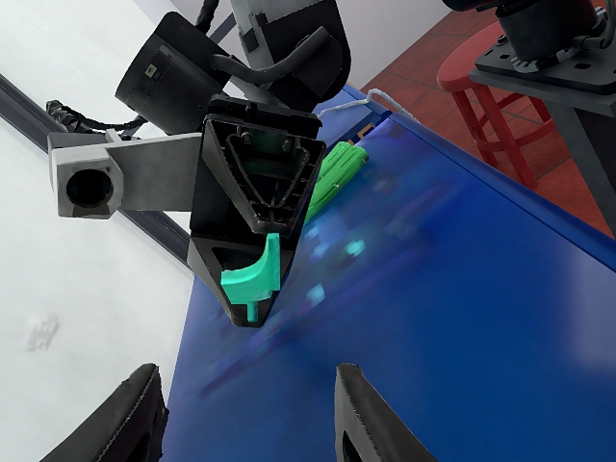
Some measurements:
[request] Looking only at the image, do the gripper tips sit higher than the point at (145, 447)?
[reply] yes
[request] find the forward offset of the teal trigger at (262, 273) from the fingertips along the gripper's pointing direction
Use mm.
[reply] 61 millimeters
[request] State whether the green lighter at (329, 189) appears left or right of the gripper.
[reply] right
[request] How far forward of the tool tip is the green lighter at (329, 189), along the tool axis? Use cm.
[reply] 39.1 centimeters
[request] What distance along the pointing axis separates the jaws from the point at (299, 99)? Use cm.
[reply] 22.0 centimeters
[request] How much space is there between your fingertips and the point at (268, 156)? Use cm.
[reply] 13.3 centimeters
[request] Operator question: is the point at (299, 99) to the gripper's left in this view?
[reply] no
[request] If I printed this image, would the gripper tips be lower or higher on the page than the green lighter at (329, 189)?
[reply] lower
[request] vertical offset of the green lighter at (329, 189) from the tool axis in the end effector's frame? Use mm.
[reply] down: 104 millimeters
